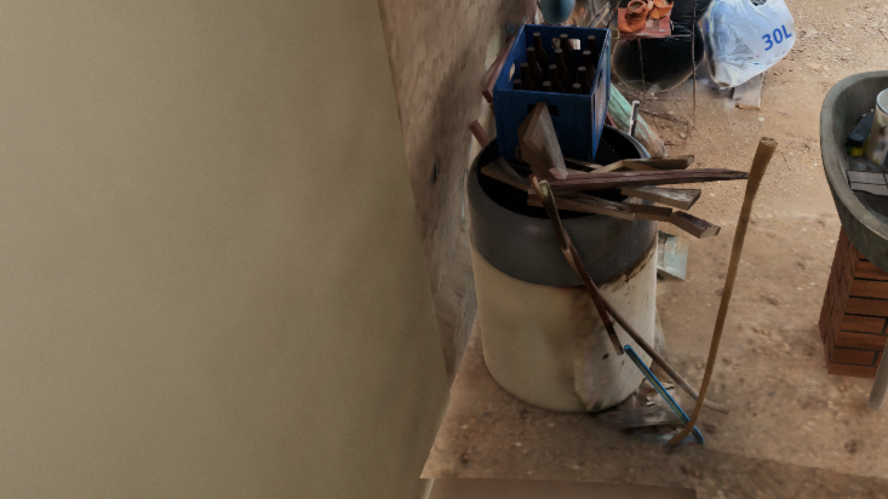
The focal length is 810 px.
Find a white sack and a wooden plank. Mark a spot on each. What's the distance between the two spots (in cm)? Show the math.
White sack: pixel (758, 24), depth ~ 398.3 cm
Wooden plank: pixel (682, 201), depth ~ 205.9 cm
Gap in the image plane ~ 102.5 cm
Depth gap = 398.3 - 205.9 = 192.4 cm
Distance = sqrt(gap in the image plane**2 + depth gap**2) = sqrt(102.5**2 + 192.4**2) = 218.0 cm
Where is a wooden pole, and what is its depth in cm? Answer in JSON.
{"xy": [755, 178], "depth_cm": 184.9}
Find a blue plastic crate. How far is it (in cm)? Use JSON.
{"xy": [568, 97], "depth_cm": 223.4}
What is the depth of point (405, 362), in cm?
214.3
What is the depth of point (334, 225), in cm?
164.8
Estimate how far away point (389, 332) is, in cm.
200.8
